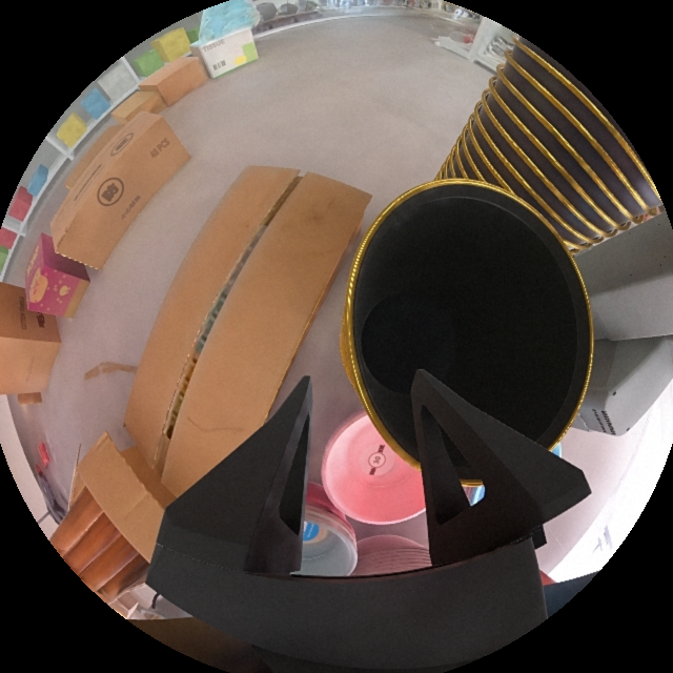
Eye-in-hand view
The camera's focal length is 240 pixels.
the printed carton at 100,226 ↔ the spot at pixel 450,434 distance	115.5 cm
depth at the pink carton at 73,280	56.8 cm
point-to-point distance the pink carton at 73,280–the spot at pixel 535,201	138.5 cm
distance camera to the printed carton at 100,226	54.8 cm
the spot at pixel 430,240 depth estimate	23.9 cm
camera range to the spot at pixel 450,434	6.4 cm
distance from camera to the spot at pixel 282,292	46.9 cm
closest to lens, the spot at pixel 535,201 or the spot at pixel 297,172	the spot at pixel 535,201
